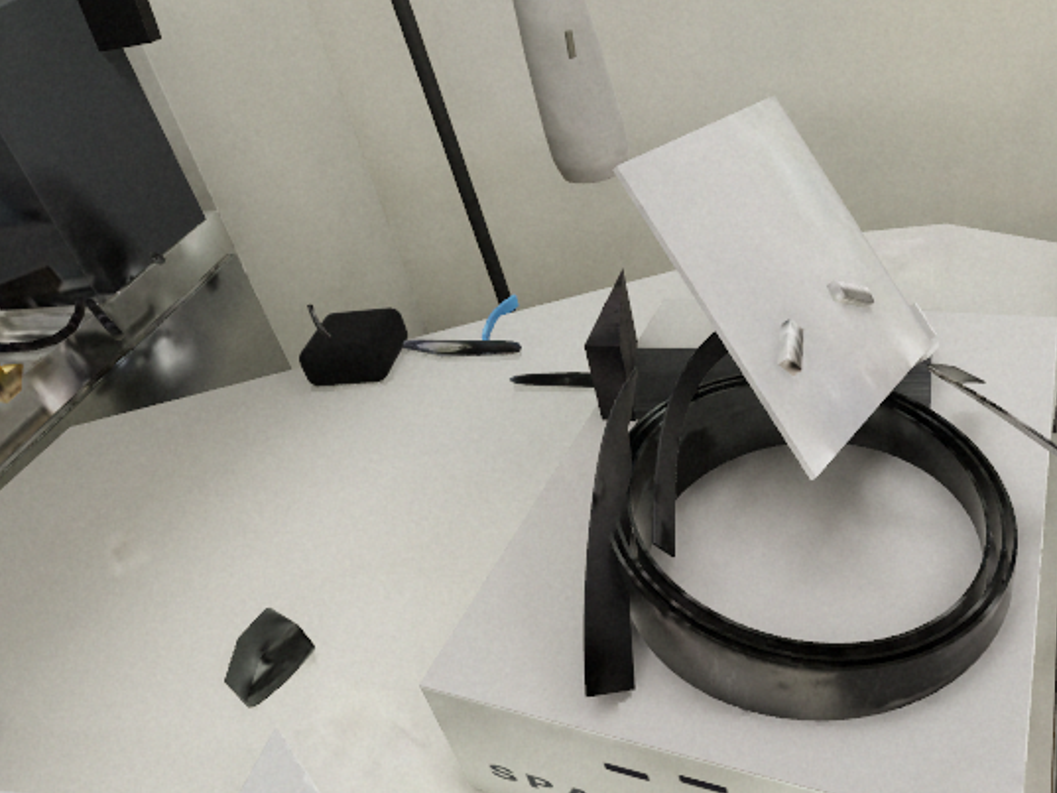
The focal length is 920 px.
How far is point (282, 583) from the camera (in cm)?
78.1
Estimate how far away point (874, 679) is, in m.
0.444
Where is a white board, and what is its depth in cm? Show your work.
Location: (729, 182)
Opposite edges: (693, 132), (873, 413)
Size in the image = sqrt((873 - 693)^2 + (413 - 132)^2) = 334 px
Actual size: about 20.3 cm
Depth = focal length * actual size / size in the image = 920 * 20.3 / 334 = 55.9 cm
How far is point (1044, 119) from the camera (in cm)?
166.0
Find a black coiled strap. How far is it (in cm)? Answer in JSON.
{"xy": [624, 514], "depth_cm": 52.4}
